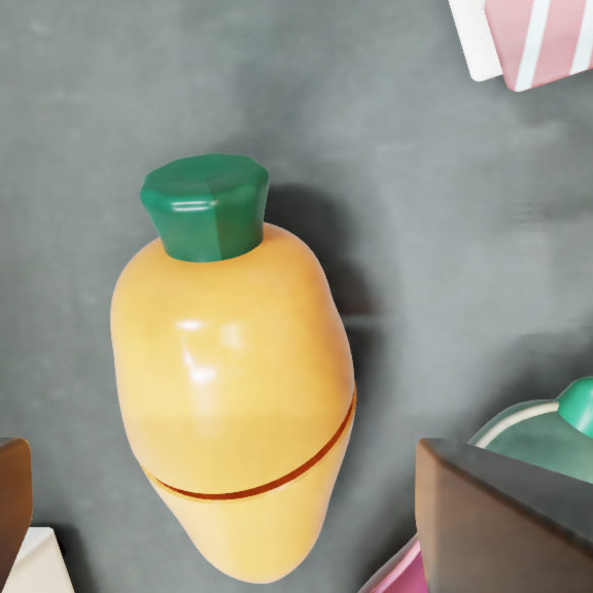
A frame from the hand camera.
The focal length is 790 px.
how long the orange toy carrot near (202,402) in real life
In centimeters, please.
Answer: I'd put the orange toy carrot near (202,402) at 5.2 cm.
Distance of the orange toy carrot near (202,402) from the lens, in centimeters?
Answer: The camera is 11.4 cm from the orange toy carrot near (202,402).
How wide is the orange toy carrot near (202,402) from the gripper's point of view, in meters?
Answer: Roughly 0.035 m.
